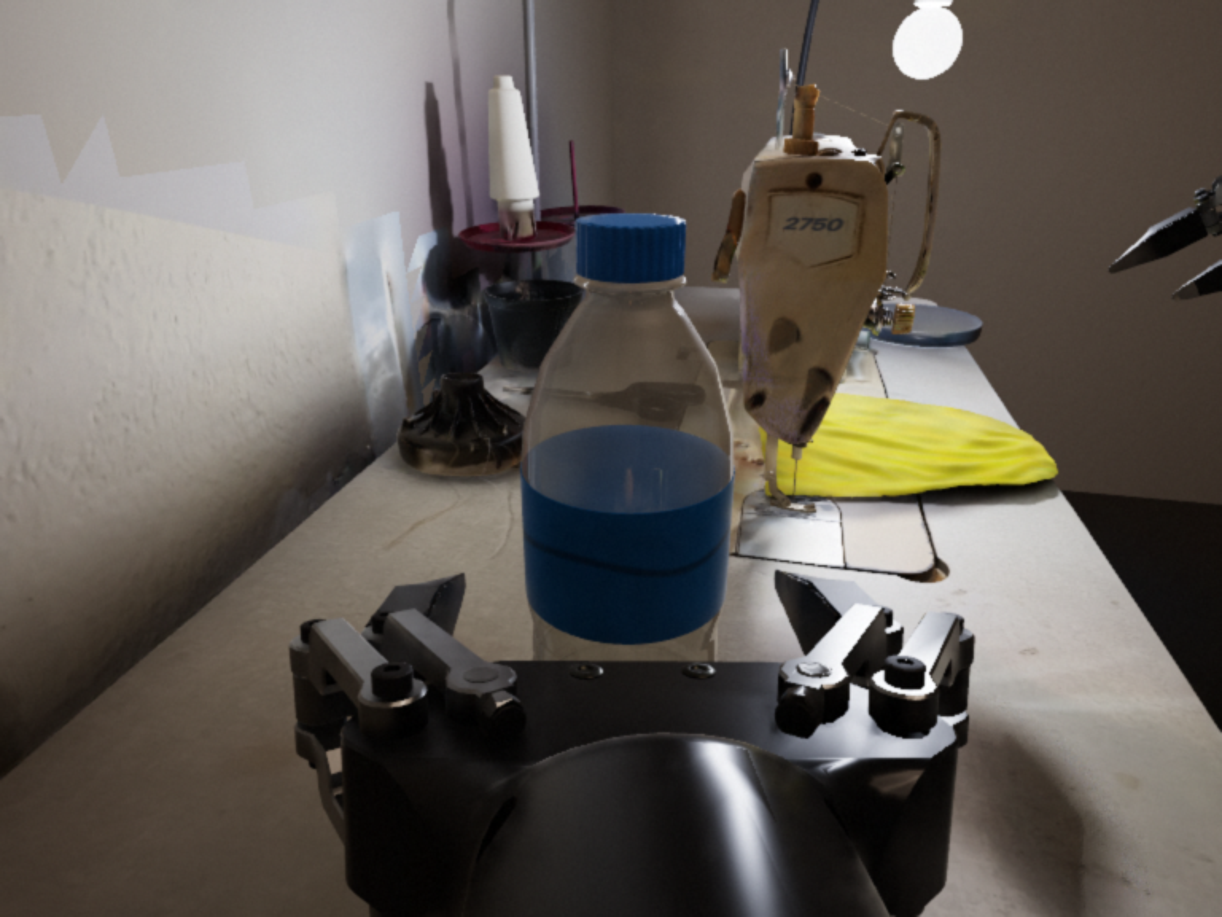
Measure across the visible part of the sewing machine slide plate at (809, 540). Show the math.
Physical span ≈ 6.4 cm
Opposite edges: (739, 535), (841, 546)
Span in pixels = √((841 − 739)² + (546 − 535)²) = 103 px
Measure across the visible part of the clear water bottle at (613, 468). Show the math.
Physical span ≈ 6.1 cm
Opposite edges: (520, 468), (734, 468)
Span in pixels = 734 − 520 = 214 px
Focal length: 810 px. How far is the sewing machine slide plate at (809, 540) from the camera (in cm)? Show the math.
Distance = focal length × physical span ÷ span in pixels = 810 × 6.4 ÷ 103 = 50.3 cm
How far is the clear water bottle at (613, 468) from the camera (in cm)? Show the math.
Distance = focal length × physical span ÷ span in pixels = 810 × 6.1 ÷ 214 = 23.1 cm
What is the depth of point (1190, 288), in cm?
46.9
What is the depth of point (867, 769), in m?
0.112
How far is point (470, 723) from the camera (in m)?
0.120
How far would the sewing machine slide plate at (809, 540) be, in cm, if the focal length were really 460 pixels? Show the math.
Distance = focal length × physical span ÷ span in pixels = 460 × 6.4 ÷ 103 = 28.6 cm
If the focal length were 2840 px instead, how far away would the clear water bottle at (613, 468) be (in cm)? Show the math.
Distance = focal length × physical span ÷ span in pixels = 2840 × 6.1 ÷ 214 = 81.0 cm
